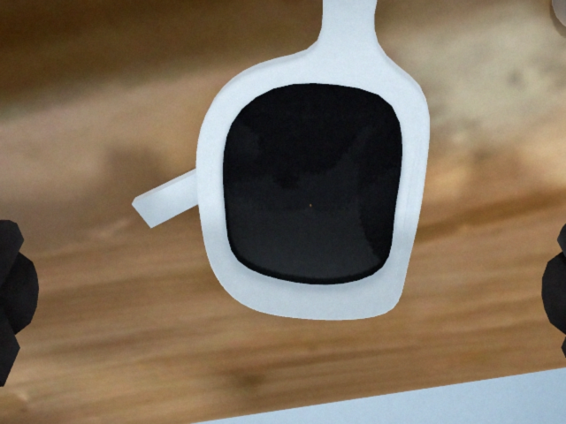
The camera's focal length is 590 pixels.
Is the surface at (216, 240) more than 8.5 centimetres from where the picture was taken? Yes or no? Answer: Yes
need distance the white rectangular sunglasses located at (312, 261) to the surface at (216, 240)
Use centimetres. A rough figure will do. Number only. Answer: 2
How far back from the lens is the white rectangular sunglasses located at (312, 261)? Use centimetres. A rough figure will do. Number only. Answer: 14
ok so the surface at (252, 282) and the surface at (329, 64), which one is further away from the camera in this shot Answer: surface at (252, 282)
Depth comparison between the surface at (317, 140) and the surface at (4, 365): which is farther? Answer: surface at (317, 140)
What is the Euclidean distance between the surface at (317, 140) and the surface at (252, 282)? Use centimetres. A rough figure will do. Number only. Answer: 4
